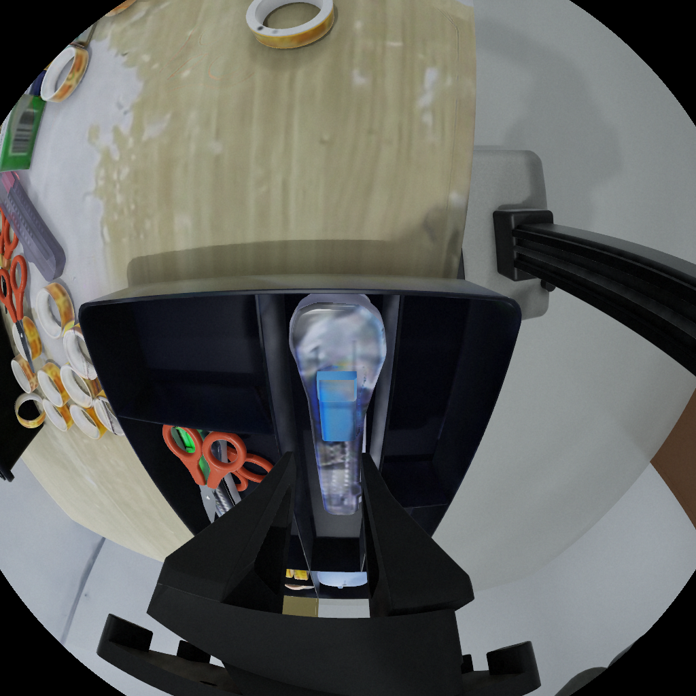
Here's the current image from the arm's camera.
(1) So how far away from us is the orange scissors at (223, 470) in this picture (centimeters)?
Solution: around 13.8 centimeters
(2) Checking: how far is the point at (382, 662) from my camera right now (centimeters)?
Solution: around 3.0 centimeters
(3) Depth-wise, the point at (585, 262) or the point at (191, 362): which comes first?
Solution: the point at (191, 362)
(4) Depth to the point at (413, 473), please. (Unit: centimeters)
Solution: around 15.9 centimeters
